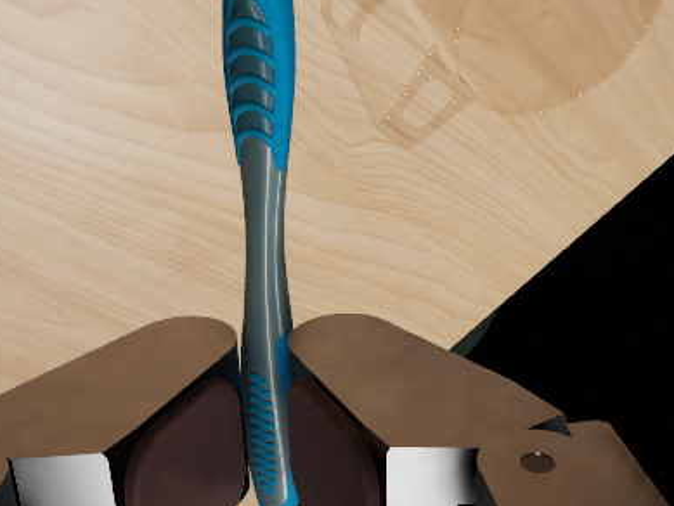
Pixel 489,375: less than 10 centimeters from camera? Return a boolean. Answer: False
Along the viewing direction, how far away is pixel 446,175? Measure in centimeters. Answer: ~48.6 centimeters
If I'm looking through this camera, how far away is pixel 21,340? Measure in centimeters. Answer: ~45.0 centimeters
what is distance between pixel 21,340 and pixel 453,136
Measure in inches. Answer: ~8.9 inches
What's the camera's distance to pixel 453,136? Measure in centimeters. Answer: ~46.8 centimeters
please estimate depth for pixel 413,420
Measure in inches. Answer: ~6.0 inches
